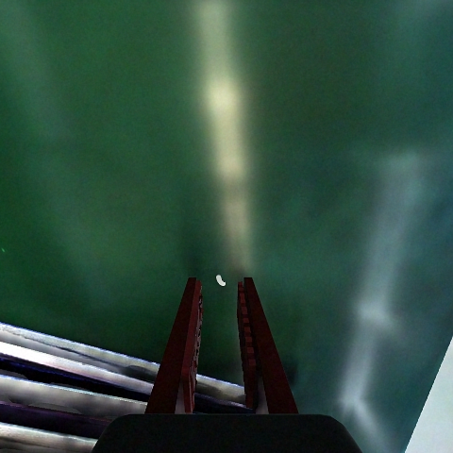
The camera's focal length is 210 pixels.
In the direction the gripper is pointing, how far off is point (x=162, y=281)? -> 1.8 cm ahead.
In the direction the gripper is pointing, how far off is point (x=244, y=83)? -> 1.8 cm ahead.
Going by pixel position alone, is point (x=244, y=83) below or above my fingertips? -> In the picture, point (x=244, y=83) is above the fingertips.
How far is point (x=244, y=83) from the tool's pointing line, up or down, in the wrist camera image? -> Looks like 9.3 cm up.
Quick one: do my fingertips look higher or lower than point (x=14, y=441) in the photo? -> The fingertips are higher in the photo.
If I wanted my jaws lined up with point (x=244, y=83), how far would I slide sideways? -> 1.0 cm right.
